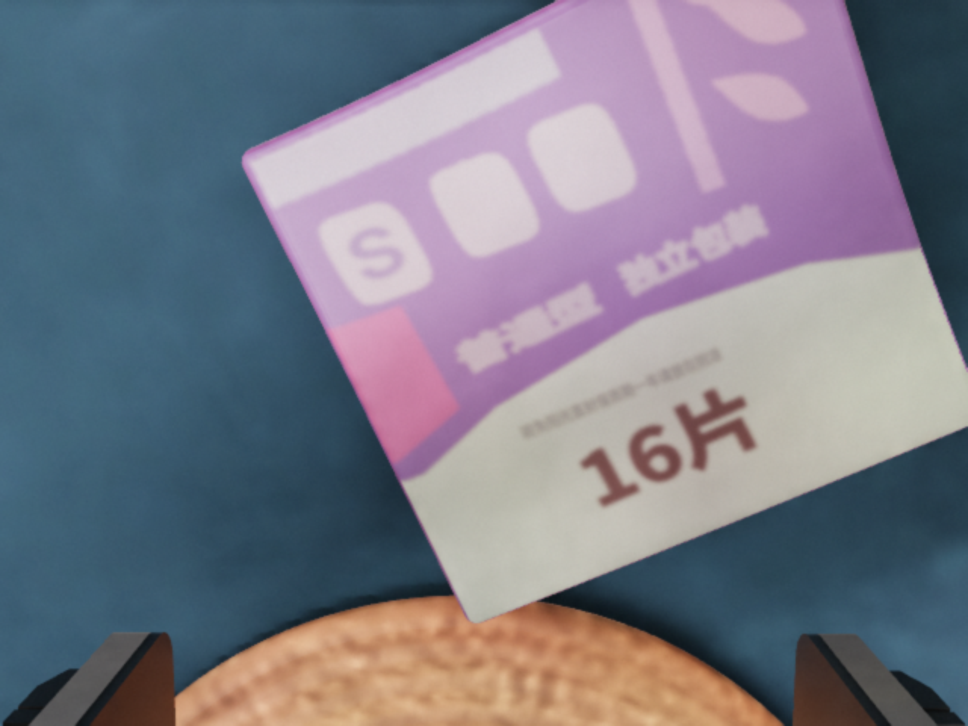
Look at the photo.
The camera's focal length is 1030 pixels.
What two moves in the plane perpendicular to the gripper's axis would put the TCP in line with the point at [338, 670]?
left by 2.5 cm / down by 1.0 cm
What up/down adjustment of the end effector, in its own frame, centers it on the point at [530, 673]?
down by 1.1 cm
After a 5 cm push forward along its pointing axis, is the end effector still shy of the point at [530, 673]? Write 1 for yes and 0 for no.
0
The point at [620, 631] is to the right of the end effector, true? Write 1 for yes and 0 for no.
1
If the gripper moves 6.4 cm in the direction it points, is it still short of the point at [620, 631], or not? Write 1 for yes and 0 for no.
0
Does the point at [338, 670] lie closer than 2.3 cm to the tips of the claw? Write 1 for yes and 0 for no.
0
